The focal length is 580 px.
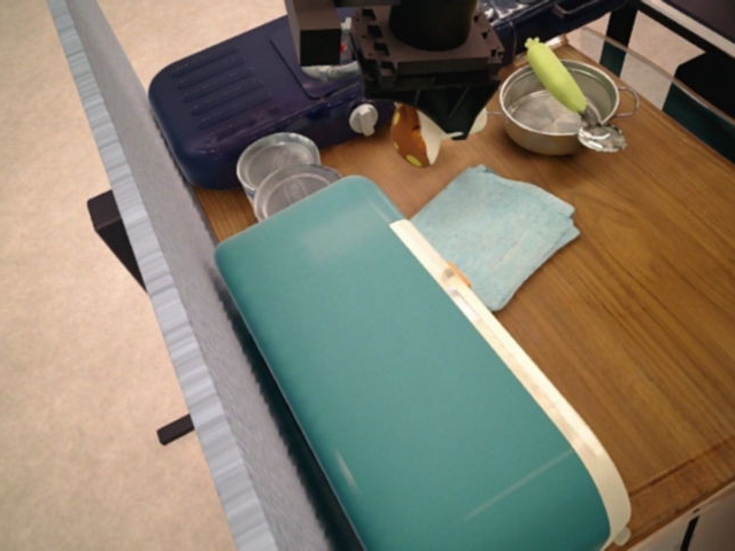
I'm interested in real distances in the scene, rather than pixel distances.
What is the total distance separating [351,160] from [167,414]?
835 mm

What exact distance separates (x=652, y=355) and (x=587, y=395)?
0.056 meters

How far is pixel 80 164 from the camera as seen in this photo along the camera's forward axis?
1643 millimetres

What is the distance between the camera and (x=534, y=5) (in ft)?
1.877

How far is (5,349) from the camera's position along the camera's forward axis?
4.323ft

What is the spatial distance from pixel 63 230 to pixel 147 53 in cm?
73.9

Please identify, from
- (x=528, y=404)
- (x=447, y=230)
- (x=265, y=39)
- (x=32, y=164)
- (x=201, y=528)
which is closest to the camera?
(x=528, y=404)

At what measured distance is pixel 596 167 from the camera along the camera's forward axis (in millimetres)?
505

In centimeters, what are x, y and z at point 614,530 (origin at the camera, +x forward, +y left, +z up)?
(23.3, -9.8, -10.1)

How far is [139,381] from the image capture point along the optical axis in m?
1.225

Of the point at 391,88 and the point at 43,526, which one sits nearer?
the point at 391,88

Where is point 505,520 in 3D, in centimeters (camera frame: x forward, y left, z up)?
(21.3, -5.0, -8.9)

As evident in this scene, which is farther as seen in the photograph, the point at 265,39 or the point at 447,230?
the point at 265,39

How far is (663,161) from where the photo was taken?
499 millimetres

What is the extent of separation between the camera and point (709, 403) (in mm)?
382

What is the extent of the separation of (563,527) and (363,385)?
9.3 centimetres

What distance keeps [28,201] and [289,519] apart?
170.8 cm

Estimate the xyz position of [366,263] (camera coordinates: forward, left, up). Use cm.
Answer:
(28.4, 0.0, 0.6)

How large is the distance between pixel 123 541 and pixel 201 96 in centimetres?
86.0

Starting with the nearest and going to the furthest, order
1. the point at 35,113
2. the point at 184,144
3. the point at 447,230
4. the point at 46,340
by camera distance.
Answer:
the point at 447,230
the point at 184,144
the point at 46,340
the point at 35,113

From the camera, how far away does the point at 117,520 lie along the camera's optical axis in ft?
3.504

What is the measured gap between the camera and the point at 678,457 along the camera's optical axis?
0.366 meters

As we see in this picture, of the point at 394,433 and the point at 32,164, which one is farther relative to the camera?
the point at 32,164
